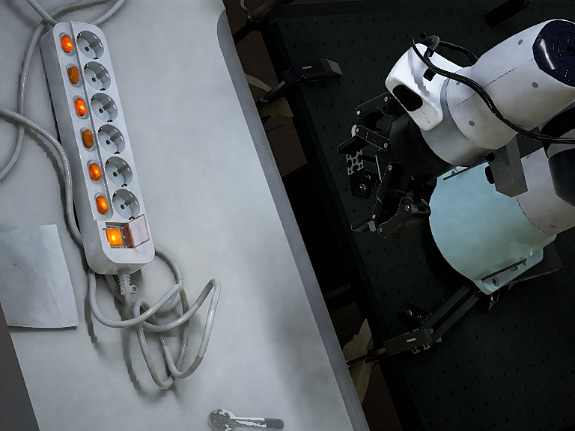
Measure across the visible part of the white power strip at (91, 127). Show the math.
Actual size ≈ 32.4 cm
Edge pixels: (68, 22), (126, 279)
Size in pixels = sqrt((126 - 68)^2 + (279 - 22)^2) = 263 px
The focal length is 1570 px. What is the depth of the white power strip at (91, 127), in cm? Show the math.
Distance from the camera = focal length * actual size / size in pixels = 1570 * 32.4 / 263 = 193.4 cm
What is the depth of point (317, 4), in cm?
221.5
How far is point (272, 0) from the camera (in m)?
2.280
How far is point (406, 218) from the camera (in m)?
1.616
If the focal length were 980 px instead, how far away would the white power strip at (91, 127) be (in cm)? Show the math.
Distance from the camera = focal length * actual size / size in pixels = 980 * 32.4 / 263 = 120.7 cm
